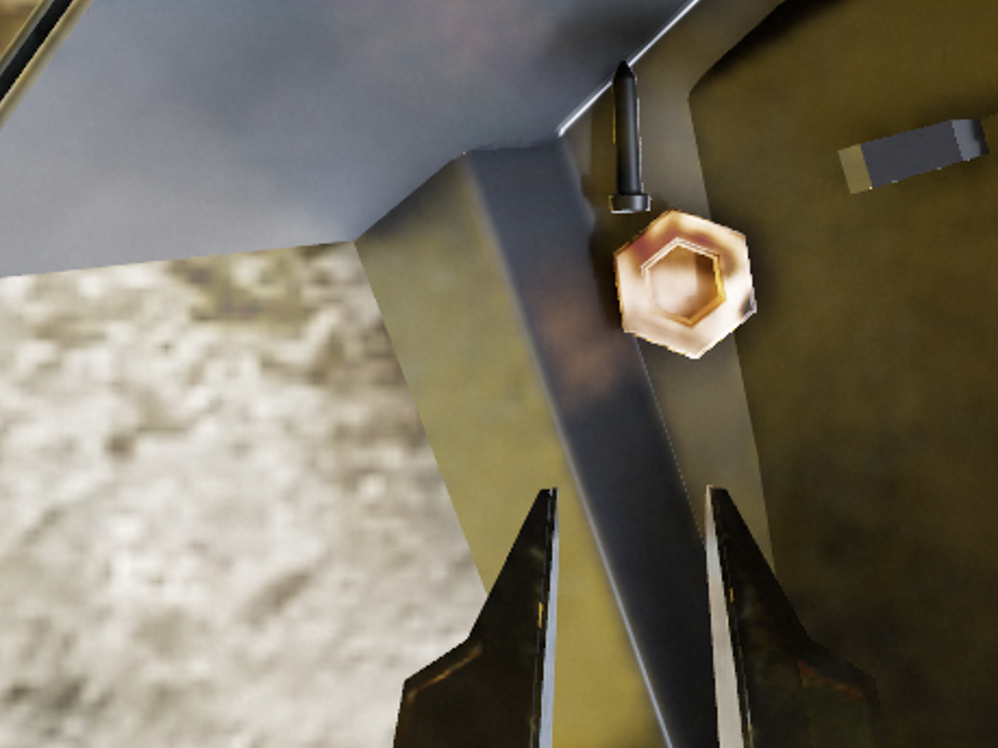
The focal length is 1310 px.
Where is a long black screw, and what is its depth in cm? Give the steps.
Position in the image: (625, 196)
Edges: (629, 65), (629, 213)
Apparent span = 213 - 65 = 148 px
Real span ≈ 2.7 cm
Distance = focal length × real span / apparent span = 1310 × 2.7 / 148 = 23.9 cm
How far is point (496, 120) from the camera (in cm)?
21.7
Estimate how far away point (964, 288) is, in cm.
22.8
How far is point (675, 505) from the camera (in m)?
0.24
